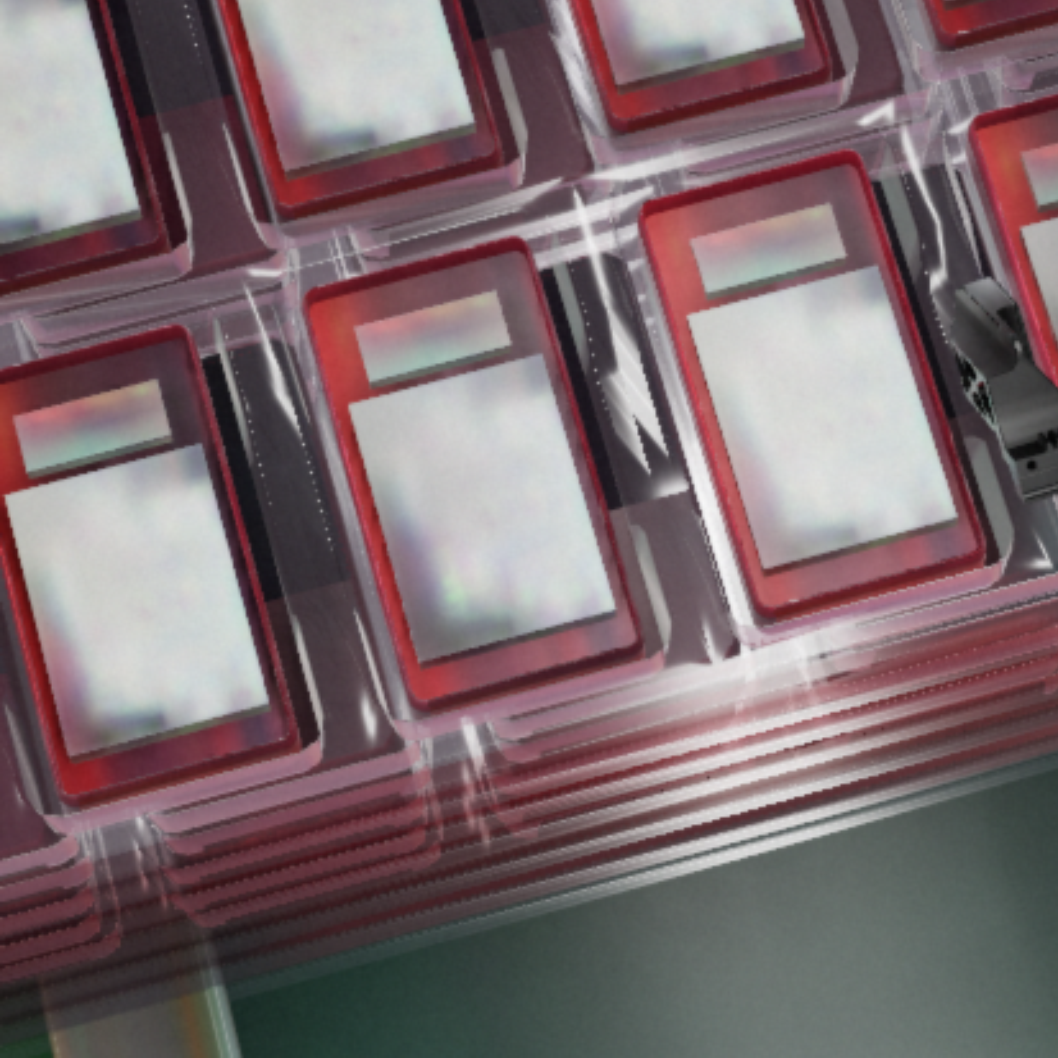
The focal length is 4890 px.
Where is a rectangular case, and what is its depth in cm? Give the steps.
Position in the image: (833, 421)
Edges: (691, 421), (924, 351)
Span in the image = sqrt((924 - 691)**2 + (421 - 351)**2) = 243 px
Actual span ~ 6.0 cm
Depth = focal length * actual span / span in the image = 4890 * 6.0 / 243 = 120.7 cm
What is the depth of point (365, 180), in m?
1.225
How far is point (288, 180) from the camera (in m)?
1.225
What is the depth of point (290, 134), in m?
1.222
